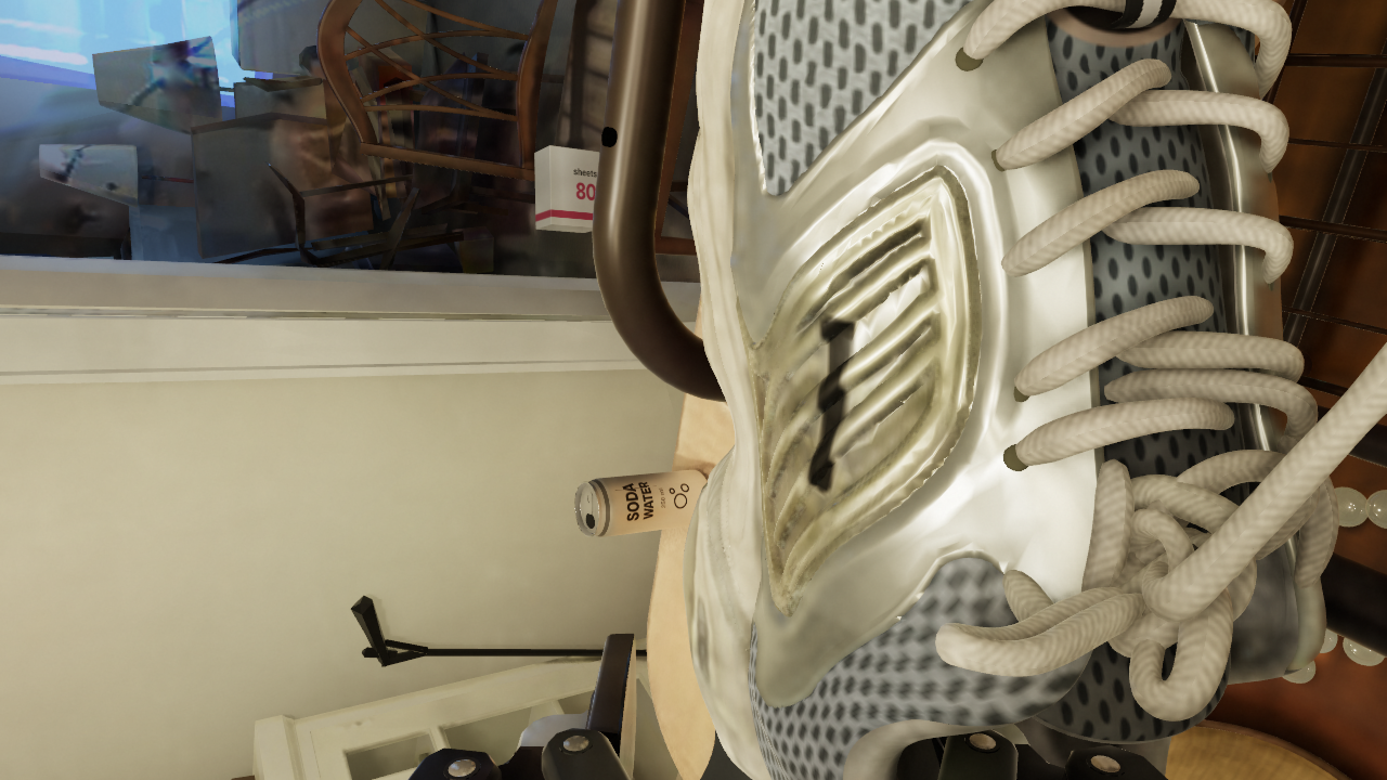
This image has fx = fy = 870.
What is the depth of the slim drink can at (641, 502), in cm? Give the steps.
Real size ≈ 5.7 cm
Opposite edges: (639, 474), (644, 531)
Apparent size = √((644 − 639)² + (531 − 474)²) = 57 px
Depth = focal length × real size ÷ apparent size = 870 × 5.7 ÷ 57 = 87.0 cm
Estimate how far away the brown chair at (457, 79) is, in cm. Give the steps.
Real size ≈ 44.7 cm
Opposite edges: (319, 62), (540, 90)
Apparent size = √((540 − 319)² + (90 − 62)²) = 223 px
Depth = focal length × real size ÷ apparent size = 870 × 44.7 ÷ 223 = 174.4 cm
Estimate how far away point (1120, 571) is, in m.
0.119
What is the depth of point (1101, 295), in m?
0.131
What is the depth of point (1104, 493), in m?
0.120
